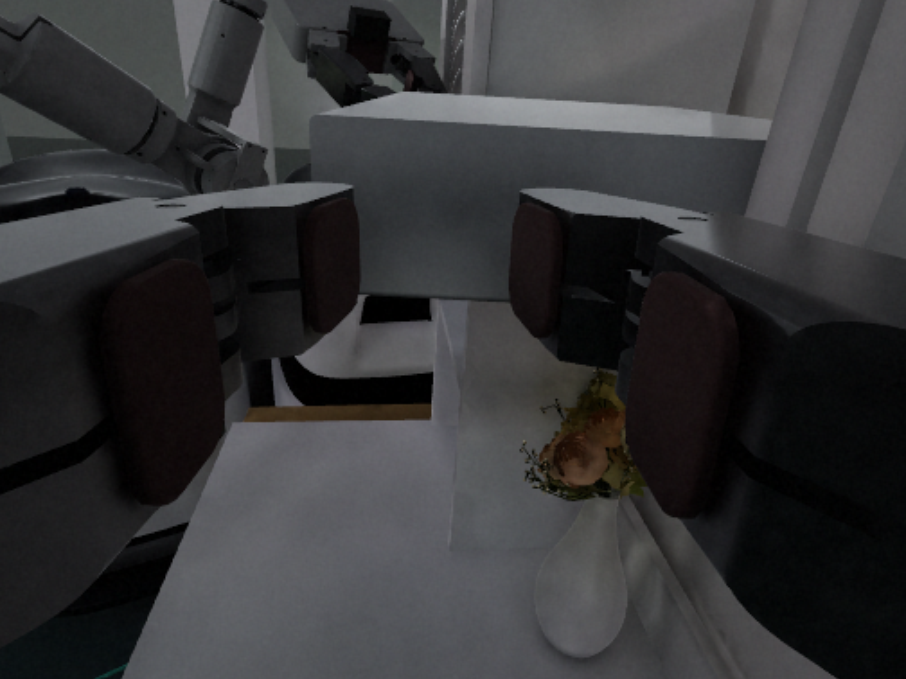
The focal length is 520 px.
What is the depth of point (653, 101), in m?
0.506
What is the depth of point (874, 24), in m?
0.110
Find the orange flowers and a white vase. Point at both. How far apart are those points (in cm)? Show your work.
Orange flowers: at (597, 421), depth ~ 52.1 cm
White vase: at (597, 613), depth ~ 55.7 cm
Difference across the image ~ 21.2 cm
Depth difference = 55.7 - 52.1 = 3.6 cm
Straight-line distance = sqrt(difference across the image**2 + depth difference**2) = sqrt(21.2**2 + 3.6**2) = 21.5 cm
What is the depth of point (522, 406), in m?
0.636
